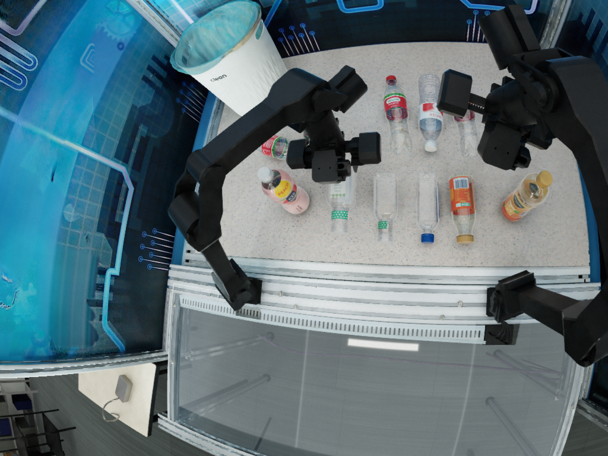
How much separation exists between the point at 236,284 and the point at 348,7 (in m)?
0.811

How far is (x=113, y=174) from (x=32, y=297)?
0.381 metres

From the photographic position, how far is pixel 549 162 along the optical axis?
549 mm

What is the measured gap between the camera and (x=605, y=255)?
0.506ft

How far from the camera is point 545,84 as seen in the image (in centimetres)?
16.1

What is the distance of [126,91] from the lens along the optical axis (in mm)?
656

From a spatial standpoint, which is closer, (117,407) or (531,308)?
(531,308)

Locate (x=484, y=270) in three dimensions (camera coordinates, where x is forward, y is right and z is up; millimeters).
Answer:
(576, 417, -98)

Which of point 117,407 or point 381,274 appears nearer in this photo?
point 381,274

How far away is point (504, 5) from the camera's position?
1.673 feet

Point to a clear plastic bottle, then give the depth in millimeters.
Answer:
(430,86), 633 millimeters

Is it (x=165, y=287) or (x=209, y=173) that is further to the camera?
(x=165, y=287)

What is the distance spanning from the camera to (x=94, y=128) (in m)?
0.577

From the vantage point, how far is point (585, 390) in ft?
1.289

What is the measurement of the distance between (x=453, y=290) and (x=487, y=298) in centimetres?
8.5

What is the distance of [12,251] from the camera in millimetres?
386

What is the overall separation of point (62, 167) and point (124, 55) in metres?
0.375

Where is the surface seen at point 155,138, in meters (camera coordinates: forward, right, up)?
(0.785, -0.458, 0.277)
